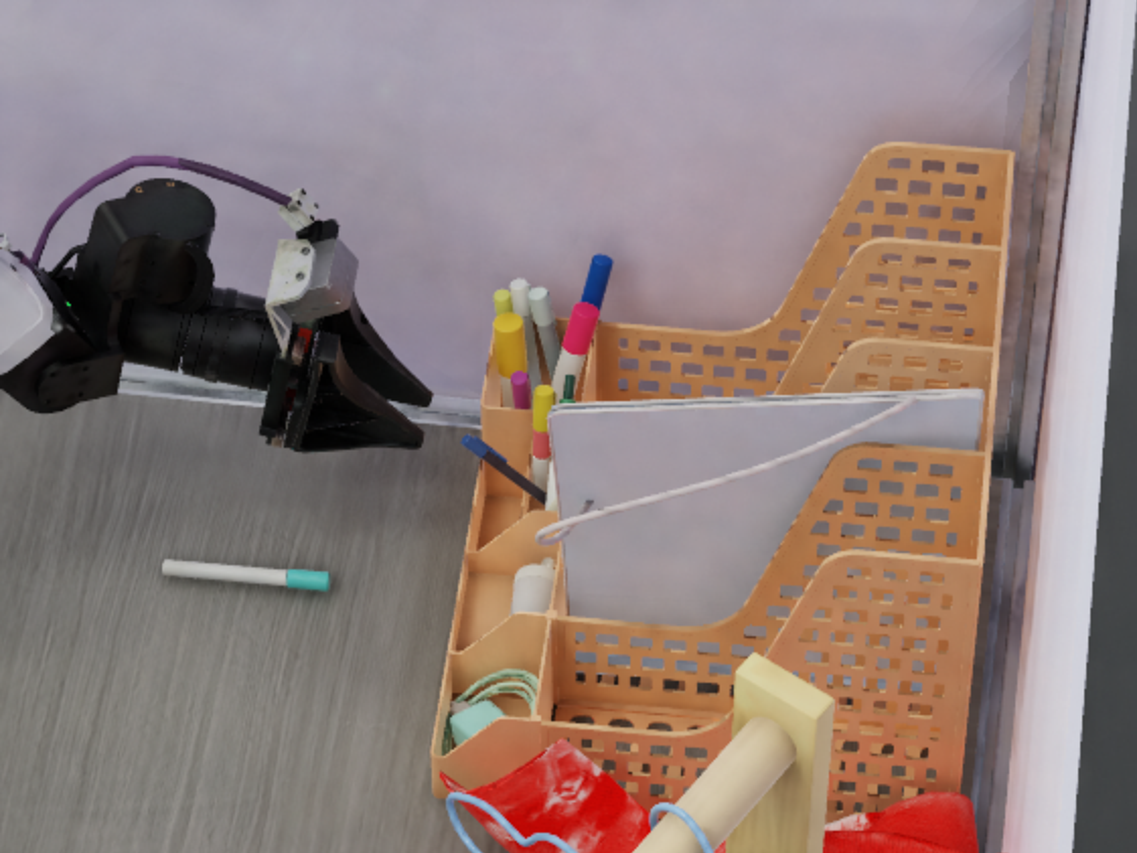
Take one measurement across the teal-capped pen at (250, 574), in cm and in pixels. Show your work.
Physical span ≈ 10.8 cm
Edges: (162, 566), (329, 582)
Span in pixels = √((329 − 162)² + (582 − 566)²) = 168 px
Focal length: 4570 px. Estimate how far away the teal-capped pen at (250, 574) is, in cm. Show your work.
Depth = focal length × physical span ÷ span in pixels = 4570 × 10.8 ÷ 168 = 293.8 cm
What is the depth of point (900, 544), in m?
2.69
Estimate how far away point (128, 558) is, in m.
2.92
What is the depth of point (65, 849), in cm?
277.7
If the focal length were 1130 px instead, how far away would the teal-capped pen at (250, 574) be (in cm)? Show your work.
Depth = focal length × physical span ÷ span in pixels = 1130 × 10.8 ÷ 168 = 72.6 cm
